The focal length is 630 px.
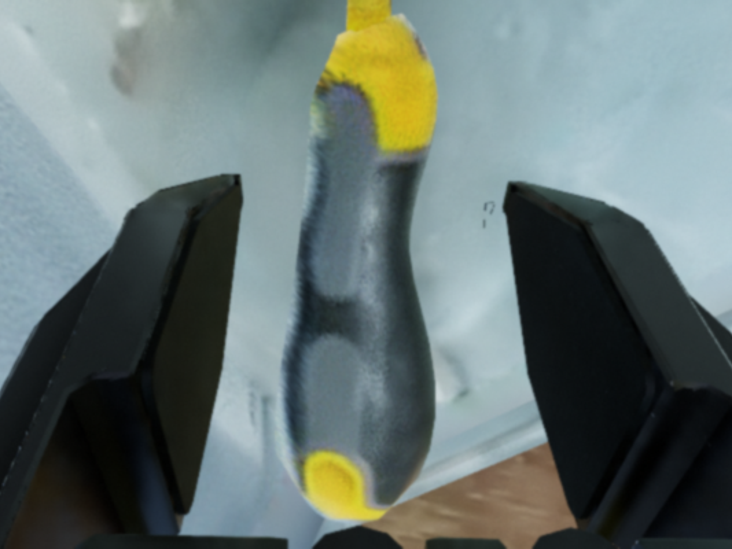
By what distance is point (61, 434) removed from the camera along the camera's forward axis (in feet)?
0.17

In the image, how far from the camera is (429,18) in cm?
11.0

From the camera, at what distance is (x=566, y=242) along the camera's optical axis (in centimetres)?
7.8

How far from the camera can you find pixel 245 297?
0.14 metres

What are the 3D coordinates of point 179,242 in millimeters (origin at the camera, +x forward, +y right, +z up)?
(69, -21, 4)

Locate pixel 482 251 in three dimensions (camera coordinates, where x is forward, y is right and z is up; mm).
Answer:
(123, 23, 4)

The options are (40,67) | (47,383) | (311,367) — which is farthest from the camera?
(40,67)

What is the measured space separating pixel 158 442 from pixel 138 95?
9.2cm

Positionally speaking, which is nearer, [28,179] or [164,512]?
[164,512]

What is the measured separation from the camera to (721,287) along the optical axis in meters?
0.11

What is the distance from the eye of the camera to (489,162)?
11.6 cm

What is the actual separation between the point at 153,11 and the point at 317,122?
0.05m

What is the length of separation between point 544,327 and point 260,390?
86 mm

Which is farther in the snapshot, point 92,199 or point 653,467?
point 92,199

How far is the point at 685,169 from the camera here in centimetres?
10.8

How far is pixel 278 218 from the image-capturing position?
0.13 metres

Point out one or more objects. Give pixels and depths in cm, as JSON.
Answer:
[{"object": "yellow black screwdriver", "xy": [324, 428], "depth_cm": 11.3}]

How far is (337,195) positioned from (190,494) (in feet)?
0.18
